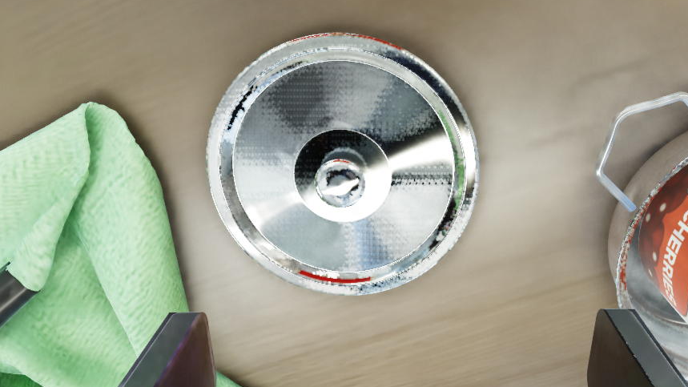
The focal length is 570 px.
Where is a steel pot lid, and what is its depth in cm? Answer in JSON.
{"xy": [362, 149], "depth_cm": 20.1}
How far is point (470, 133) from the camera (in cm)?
19.8
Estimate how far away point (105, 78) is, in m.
0.20
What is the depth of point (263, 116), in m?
0.20
